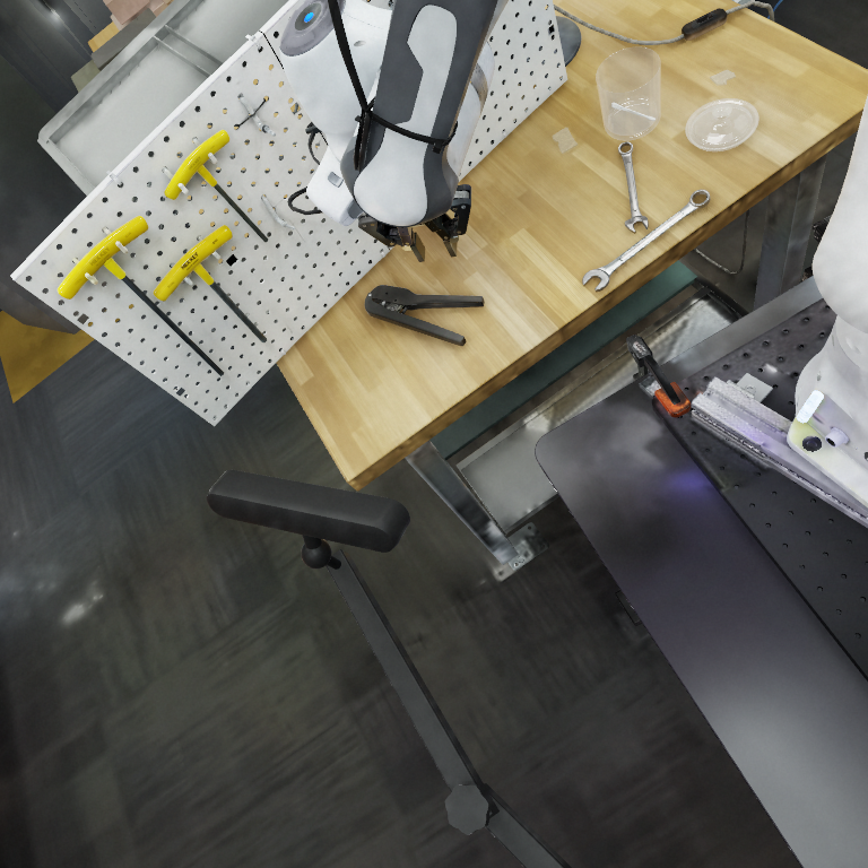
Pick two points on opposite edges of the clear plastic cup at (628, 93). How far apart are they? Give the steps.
True size ~ 8.7 cm
Opposite edges: (597, 93), (660, 93)
Apparent size = 660 - 597 = 63 px
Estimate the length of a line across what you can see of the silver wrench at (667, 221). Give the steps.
True size ~ 18.7 cm
Opposite edges: (599, 278), (706, 190)
Apparent size = sqrt((706 - 599)**2 + (278 - 190)**2) = 139 px
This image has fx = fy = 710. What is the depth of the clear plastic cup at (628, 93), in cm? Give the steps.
Distance = focal length * true size / apparent size = 710 * 8.7 / 63 = 98.0 cm
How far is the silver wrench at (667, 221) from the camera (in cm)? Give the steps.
Distance = focal length * true size / apparent size = 710 * 18.7 / 139 = 95.5 cm
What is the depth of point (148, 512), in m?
2.101
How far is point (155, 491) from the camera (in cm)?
212.5
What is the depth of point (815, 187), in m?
1.063
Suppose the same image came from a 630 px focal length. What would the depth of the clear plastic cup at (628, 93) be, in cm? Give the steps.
Distance = focal length * true size / apparent size = 630 * 8.7 / 63 = 87.0 cm
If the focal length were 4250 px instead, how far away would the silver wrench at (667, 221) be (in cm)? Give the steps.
Distance = focal length * true size / apparent size = 4250 * 18.7 / 139 = 571.8 cm
